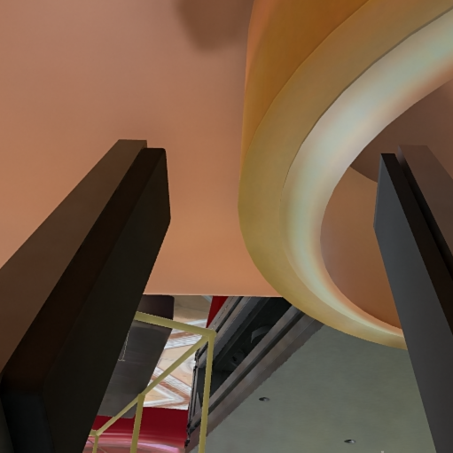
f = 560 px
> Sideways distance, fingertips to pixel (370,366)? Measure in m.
0.07 metres right.
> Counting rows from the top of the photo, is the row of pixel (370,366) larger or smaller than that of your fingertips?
Larger.
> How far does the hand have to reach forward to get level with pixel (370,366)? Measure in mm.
~246 millimetres.
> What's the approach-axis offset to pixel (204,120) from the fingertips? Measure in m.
~0.02 metres.
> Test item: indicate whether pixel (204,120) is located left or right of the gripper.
Left.
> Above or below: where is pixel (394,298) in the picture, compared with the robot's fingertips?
Below.
